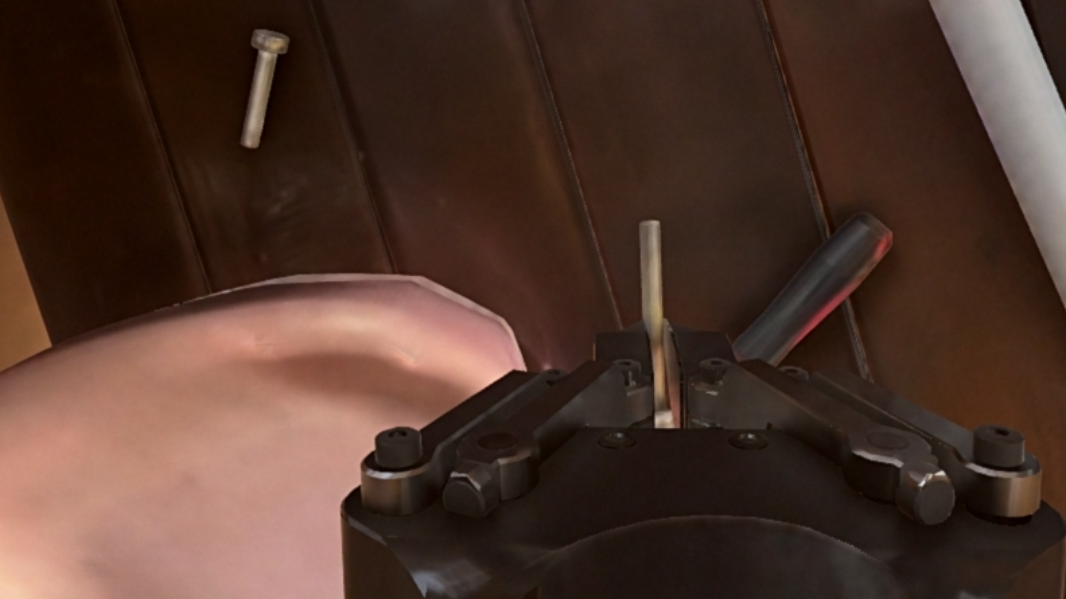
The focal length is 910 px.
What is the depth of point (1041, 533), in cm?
11.1
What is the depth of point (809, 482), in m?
0.125
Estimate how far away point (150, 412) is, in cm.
26.4
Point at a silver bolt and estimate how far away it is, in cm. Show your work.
Pixel: (279, 45)
Endpoints: (249, 147), (272, 31)
Size in the image = sqrt((272 - 249)^2 + (147 - 31)^2) = 118 px
Physical size: about 4.4 cm
Distance = focal length * physical size / size in the image = 910 * 4.4 / 118 = 33.9 cm
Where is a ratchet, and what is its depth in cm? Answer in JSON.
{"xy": [808, 292], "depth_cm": 29.6}
